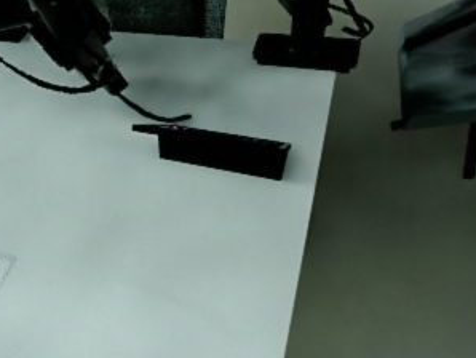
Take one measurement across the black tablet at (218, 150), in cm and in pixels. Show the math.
True size ≈ 22.3 cm
Edges: (158, 140), (285, 162)
Size in pixels = √((285 - 158)² + (162 - 140)²) = 129 px
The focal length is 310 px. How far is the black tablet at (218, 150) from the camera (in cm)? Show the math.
Depth = focal length × true size / size in pixels = 310 × 22.3 / 129 = 53.6 cm
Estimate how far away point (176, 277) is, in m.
0.469
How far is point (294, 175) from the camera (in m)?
0.520
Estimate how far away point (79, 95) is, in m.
0.682
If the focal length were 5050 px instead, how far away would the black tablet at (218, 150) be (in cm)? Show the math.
Depth = focal length × true size / size in pixels = 5050 × 22.3 / 129 = 873.0 cm
